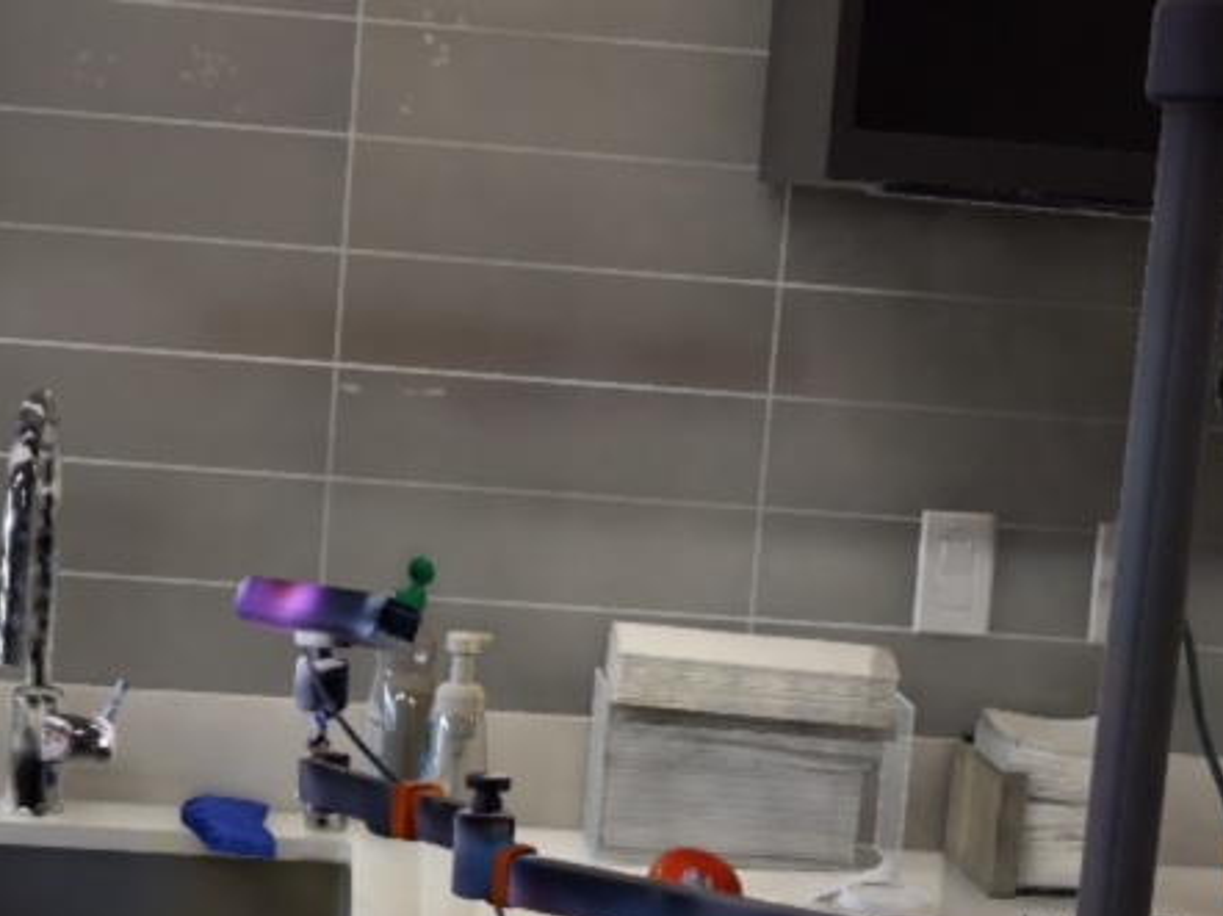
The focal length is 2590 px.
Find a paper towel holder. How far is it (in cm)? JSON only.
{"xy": [734, 803], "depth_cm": 228.4}
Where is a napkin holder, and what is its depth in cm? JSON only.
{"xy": [980, 790], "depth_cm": 229.4}
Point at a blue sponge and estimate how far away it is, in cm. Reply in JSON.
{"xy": [228, 823], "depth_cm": 225.2}
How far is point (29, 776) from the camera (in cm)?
226.9
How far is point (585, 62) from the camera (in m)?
2.32
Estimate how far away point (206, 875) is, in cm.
226.8
